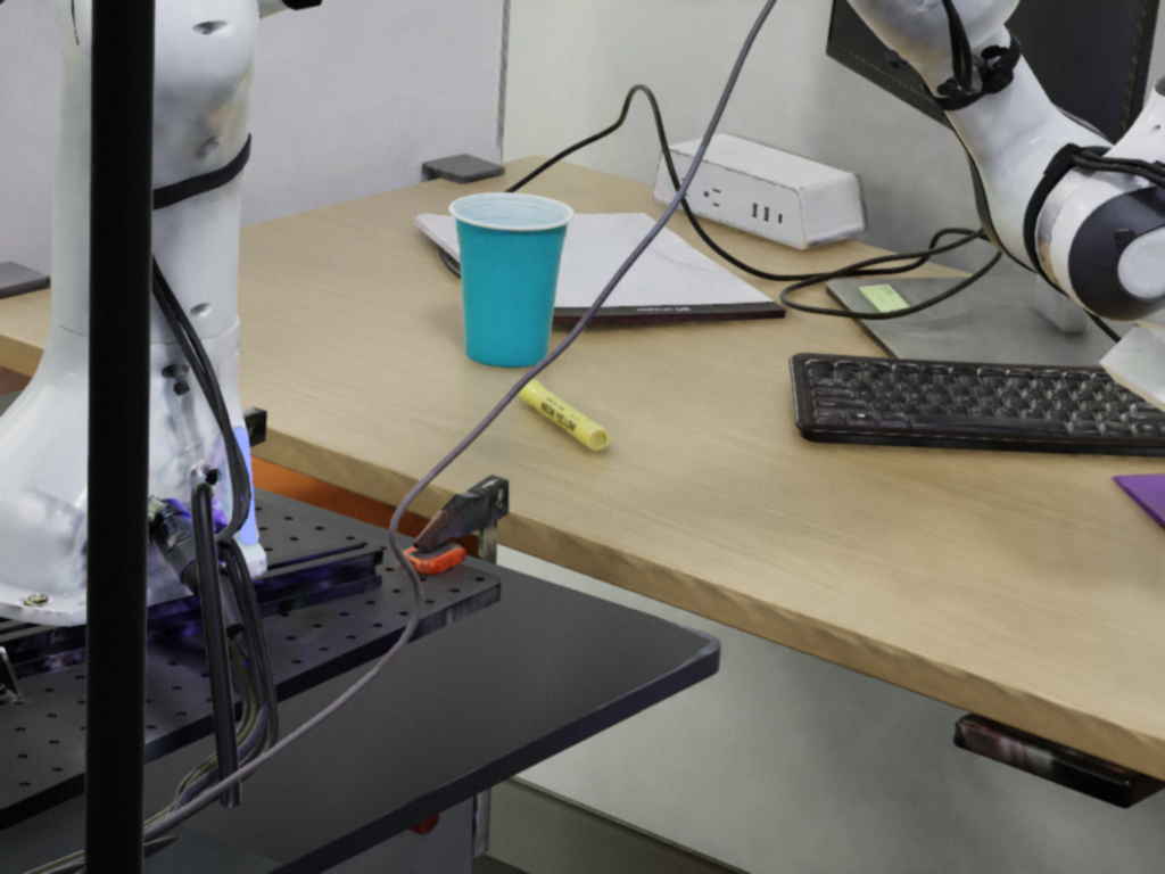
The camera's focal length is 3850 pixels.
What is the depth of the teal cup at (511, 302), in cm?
312.0
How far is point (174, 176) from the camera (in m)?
2.19
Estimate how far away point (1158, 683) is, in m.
2.43
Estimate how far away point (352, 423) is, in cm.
282.1
